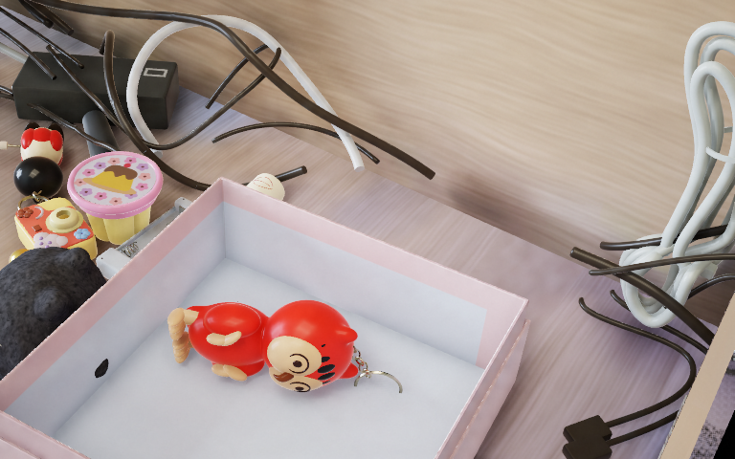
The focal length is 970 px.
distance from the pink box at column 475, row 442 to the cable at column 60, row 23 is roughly 476 millimetres
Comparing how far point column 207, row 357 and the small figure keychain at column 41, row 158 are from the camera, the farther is the small figure keychain at column 41, row 158.
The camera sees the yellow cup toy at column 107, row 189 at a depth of 591 millimetres.
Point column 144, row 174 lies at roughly 604 millimetres from the camera.
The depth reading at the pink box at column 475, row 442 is 492 millimetres.
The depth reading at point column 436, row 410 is 527 millimetres.
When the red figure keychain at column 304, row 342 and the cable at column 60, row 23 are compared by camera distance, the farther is the cable.
